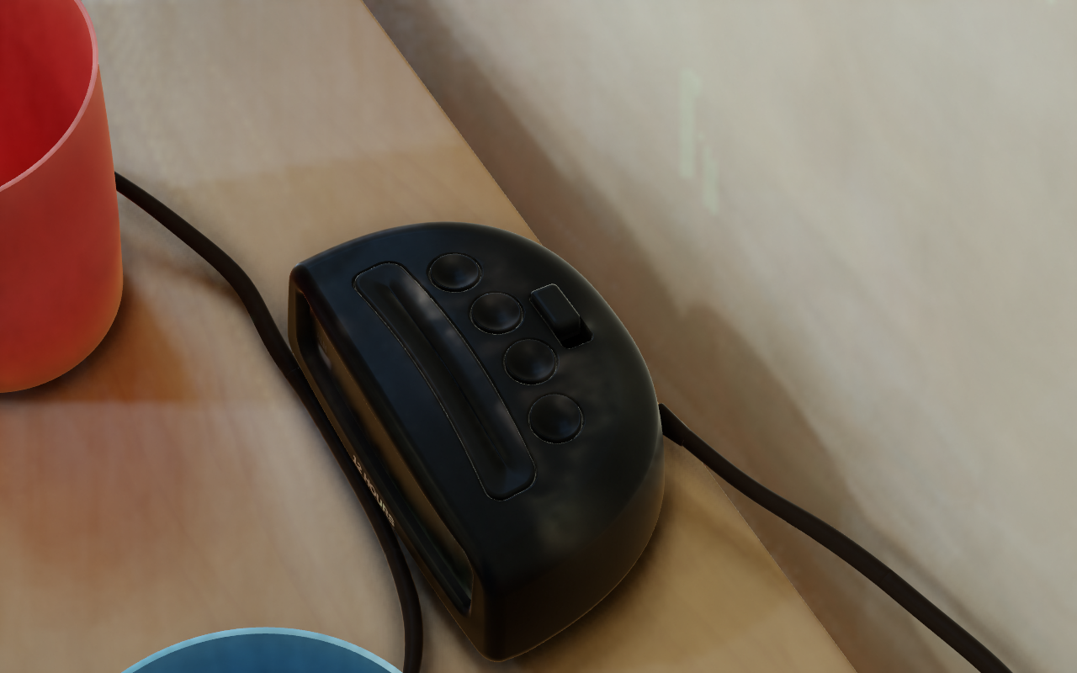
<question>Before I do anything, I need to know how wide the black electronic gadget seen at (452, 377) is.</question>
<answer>Around 3 inches</answer>
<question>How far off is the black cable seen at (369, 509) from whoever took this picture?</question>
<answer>Around 19 inches</answer>
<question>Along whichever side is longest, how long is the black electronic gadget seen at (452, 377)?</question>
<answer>Around 4 inches</answer>
